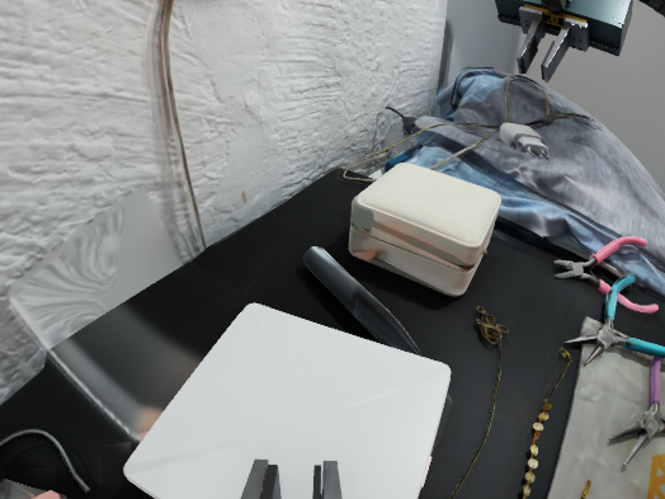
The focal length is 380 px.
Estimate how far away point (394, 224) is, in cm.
25.3
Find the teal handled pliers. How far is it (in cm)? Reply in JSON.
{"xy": [603, 343], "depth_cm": 21.5}
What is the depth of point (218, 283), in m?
0.27
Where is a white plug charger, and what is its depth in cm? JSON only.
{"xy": [536, 145], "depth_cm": 36.3}
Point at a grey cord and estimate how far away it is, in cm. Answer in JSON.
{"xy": [43, 433], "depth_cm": 16.1}
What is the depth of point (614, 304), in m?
0.24
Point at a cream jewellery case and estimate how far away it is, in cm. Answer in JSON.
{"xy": [446, 234], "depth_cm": 23.9}
